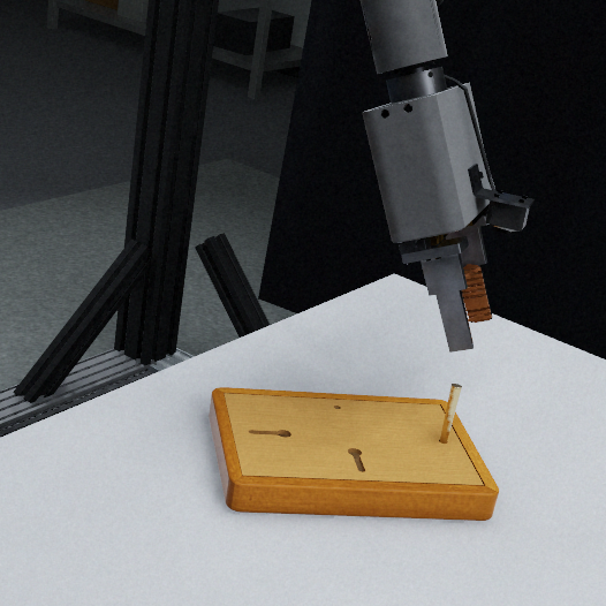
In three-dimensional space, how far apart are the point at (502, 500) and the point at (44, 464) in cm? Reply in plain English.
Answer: It comes to 29.6 centimeters.
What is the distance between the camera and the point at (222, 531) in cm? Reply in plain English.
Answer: 70.2 centimeters or so.
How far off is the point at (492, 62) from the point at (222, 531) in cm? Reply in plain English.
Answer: ~150.1 centimeters
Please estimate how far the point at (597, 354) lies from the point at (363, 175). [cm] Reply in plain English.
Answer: approx 55.3 centimeters
